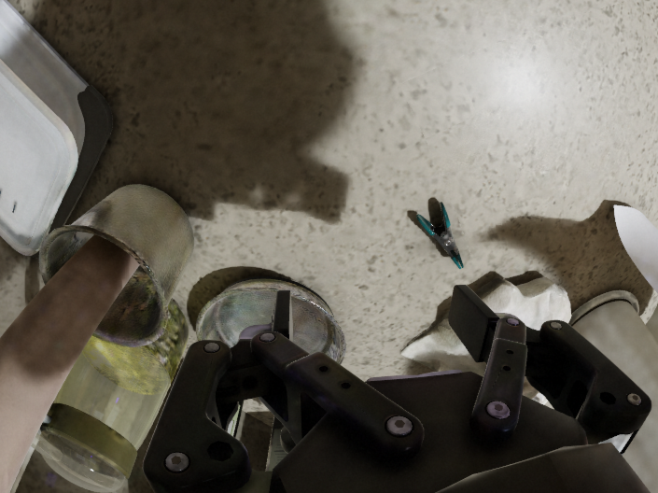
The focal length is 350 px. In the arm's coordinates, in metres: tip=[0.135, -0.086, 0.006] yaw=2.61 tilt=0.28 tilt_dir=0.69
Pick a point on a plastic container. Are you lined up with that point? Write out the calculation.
Plastic container: pixel (78, 99)
Spot straight below the gripper: (361, 211)
Offset right in the picture ≈ -0.205 m
Offset up in the picture ≈ 0.099 m
Picture right, in the arm's axes = (cos(yaw), sin(yaw)) = (cos(2.61), sin(2.61)) = (-0.862, 0.507)
Picture up, in the arm's axes = (-sin(yaw), cos(yaw)) = (-0.507, -0.862)
Move = offset right · picture right + offset up · picture up = -0.205 · (-0.862, 0.507) + 0.099 · (-0.507, -0.862) = (0.127, -0.189) m
Goal = tip + move = (0.135, -0.086) + (0.127, -0.189) = (0.262, -0.275) m
Length of the move = √(0.127² + (-0.189)²) = 0.228 m
Lined up (within 0.02 m)? 0.228 ≥ 0.02, so no
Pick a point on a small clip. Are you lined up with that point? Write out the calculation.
Small clip: pixel (445, 241)
Spot straight below the gripper: (361, 211)
Offset right in the picture ≈ 0.060 m
Offset up in the picture ≈ -0.012 m
Picture right, in the arm's axes = (cos(yaw), sin(yaw)) = (cos(2.61), sin(2.61)) = (-0.862, 0.507)
Picture up, in the arm's axes = (-sin(yaw), cos(yaw)) = (-0.507, -0.862)
Move = offset right · picture right + offset up · picture up = 0.060 · (-0.862, 0.507) + (-0.012) · (-0.507, -0.862) = (-0.046, 0.041) m
Goal = tip + move = (0.135, -0.086) + (-0.046, 0.041) = (0.089, -0.045) m
Length of the move = √((-0.046)² + 0.041²) = 0.062 m
Lined up (within 0.02 m)? 0.062 ≥ 0.02, so no
